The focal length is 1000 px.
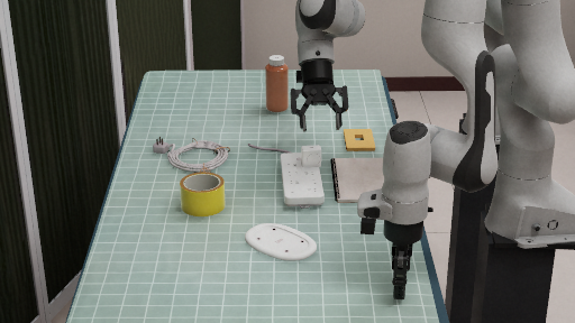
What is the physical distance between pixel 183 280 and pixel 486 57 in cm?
73.2

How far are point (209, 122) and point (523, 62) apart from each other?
99.2 centimetres

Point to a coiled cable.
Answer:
(174,159)

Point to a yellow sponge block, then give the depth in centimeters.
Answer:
[365, 144], 251.9 centimeters

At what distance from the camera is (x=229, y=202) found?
227.5 cm

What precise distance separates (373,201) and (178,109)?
39.93 inches

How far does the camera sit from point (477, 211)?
2649 millimetres

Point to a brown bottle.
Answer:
[276,74]

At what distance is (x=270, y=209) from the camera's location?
2.247 metres

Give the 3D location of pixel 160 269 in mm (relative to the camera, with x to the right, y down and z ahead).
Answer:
(-258, 219, 2026)

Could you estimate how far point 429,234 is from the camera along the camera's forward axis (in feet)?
11.611

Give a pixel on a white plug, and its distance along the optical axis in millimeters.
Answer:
(312,157), 2357 millimeters

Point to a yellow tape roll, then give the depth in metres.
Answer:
(209, 193), 2.193 metres

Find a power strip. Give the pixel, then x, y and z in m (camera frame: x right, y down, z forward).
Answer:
[307, 194], at (0.044, 0.074, 2.249)

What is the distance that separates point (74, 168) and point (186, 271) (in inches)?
46.52

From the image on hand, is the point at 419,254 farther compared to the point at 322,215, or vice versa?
the point at 322,215

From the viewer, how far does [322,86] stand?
241.2 cm

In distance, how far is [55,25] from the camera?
286.6 cm

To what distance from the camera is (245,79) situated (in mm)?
2941

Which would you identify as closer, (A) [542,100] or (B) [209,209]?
(A) [542,100]

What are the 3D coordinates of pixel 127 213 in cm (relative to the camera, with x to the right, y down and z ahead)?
(-35.6, 11.6, 223.1)

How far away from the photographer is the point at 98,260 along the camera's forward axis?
205.7cm
